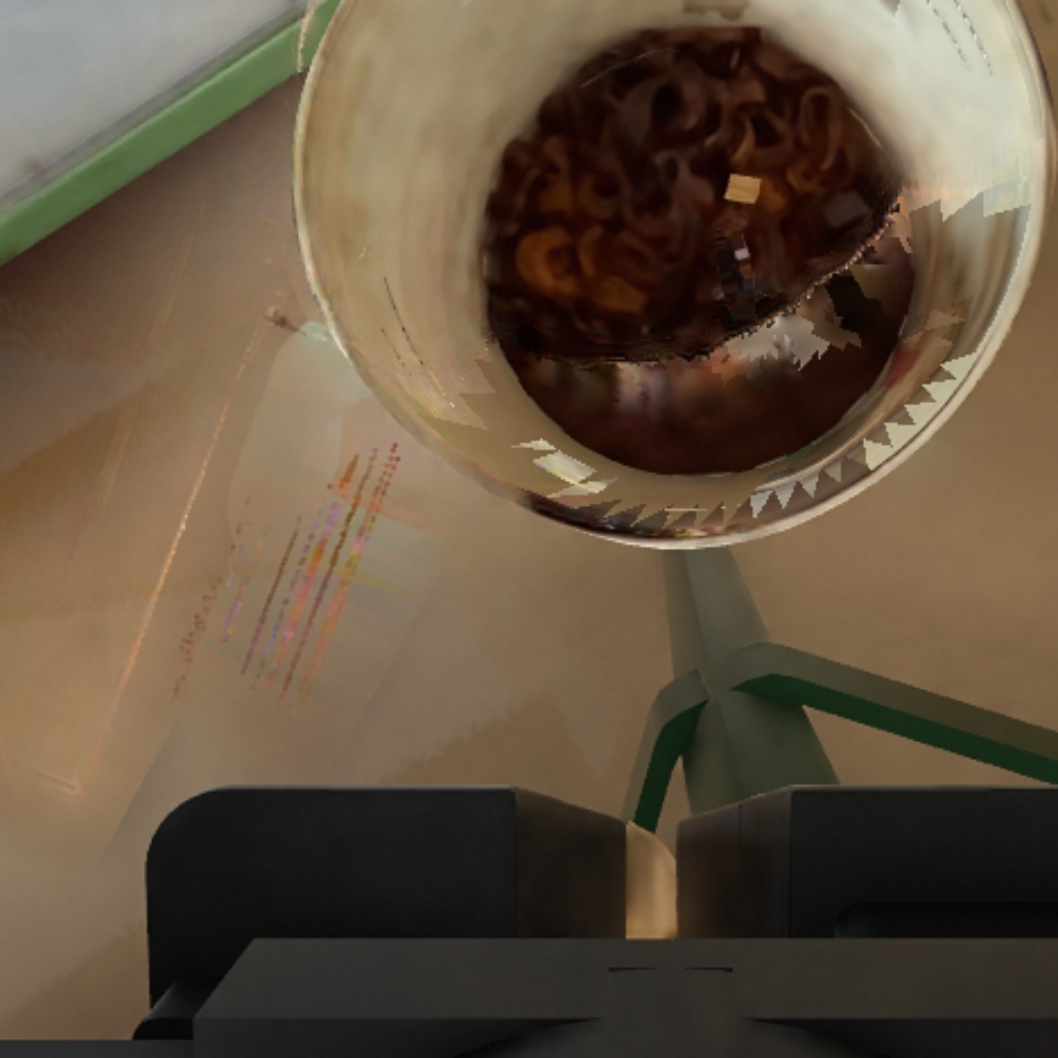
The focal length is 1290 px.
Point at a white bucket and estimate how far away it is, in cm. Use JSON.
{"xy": [403, 118], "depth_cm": 49.9}
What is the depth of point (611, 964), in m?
0.07
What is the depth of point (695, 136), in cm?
61.7
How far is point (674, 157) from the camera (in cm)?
61.3
